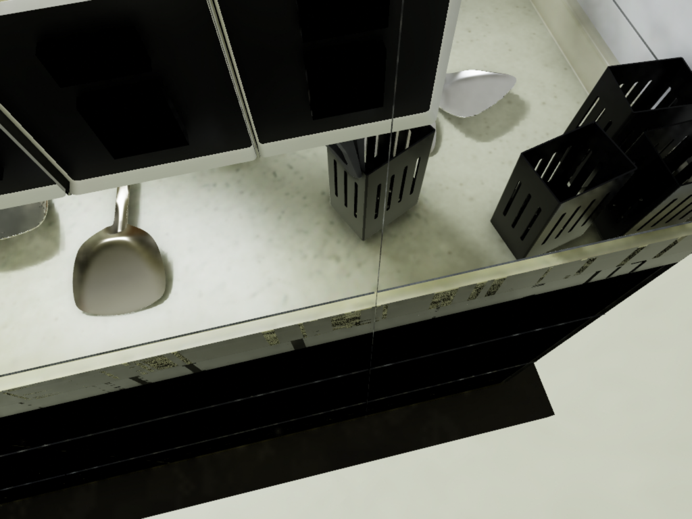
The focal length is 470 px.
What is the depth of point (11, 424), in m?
0.535
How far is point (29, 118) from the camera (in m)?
0.179
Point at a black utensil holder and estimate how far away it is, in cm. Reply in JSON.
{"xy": [515, 221], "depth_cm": 52.6}
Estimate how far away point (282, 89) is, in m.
0.194
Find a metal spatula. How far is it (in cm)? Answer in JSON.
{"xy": [130, 267], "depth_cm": 49.5}
